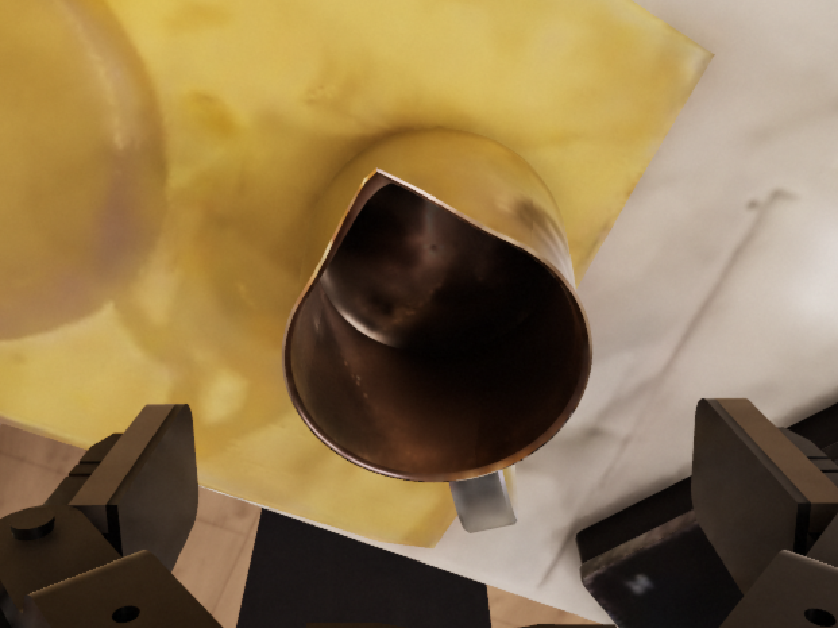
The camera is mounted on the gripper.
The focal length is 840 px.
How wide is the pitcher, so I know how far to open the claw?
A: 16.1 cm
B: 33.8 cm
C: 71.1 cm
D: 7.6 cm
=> D
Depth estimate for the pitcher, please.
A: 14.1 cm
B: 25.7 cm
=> B
